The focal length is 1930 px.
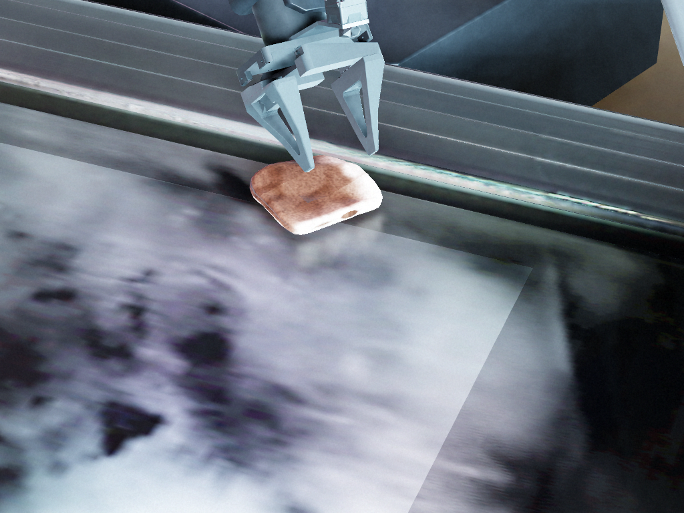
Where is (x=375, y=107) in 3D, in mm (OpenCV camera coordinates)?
(27, -123, 1594)

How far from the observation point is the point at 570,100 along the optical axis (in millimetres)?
2142

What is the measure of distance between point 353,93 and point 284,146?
3.35 inches

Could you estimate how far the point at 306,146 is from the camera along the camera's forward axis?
5.138 feet

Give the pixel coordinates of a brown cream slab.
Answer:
[316,201]

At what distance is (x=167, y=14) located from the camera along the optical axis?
1956 millimetres

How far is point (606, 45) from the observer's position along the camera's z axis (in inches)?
84.84

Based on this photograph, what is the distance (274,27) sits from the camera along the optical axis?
158.0cm

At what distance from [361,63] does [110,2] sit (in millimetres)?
506

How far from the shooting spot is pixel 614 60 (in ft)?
7.17

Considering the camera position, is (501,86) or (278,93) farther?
(501,86)

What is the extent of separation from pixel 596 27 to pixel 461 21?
0.851 feet

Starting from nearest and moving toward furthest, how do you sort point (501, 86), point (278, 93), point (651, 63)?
point (278, 93) < point (501, 86) < point (651, 63)

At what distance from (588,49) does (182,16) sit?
0.47 meters

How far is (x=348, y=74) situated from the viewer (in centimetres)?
161.3

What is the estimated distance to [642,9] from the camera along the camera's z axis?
7.168 ft

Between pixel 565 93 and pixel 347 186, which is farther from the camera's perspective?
pixel 565 93

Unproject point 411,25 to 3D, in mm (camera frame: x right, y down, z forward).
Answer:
(69, -228, 1908)
